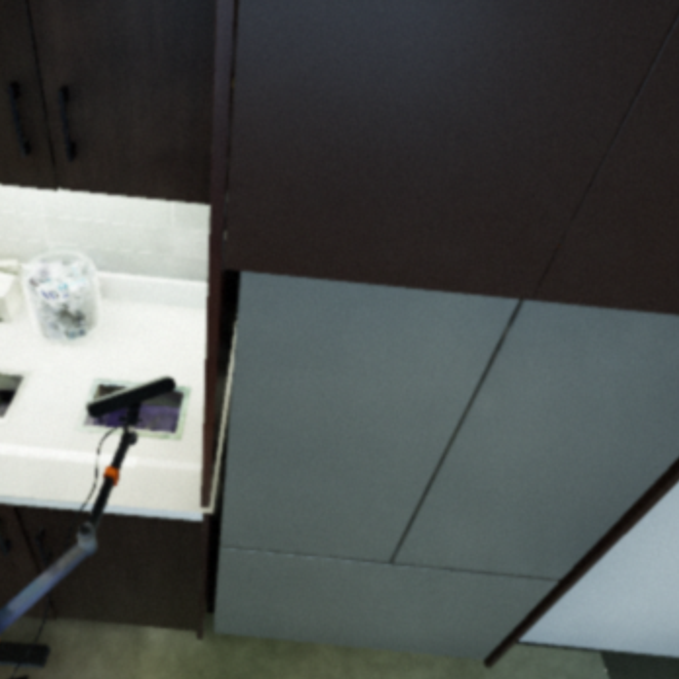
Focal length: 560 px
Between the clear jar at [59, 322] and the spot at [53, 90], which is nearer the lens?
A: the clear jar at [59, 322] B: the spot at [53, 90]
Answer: B
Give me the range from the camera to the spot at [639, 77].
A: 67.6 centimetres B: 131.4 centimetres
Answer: A
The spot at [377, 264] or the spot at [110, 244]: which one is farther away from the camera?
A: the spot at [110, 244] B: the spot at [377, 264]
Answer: A
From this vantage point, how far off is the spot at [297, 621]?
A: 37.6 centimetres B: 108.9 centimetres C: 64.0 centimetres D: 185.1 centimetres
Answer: D
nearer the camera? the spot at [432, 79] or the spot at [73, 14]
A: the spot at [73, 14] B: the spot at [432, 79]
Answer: B
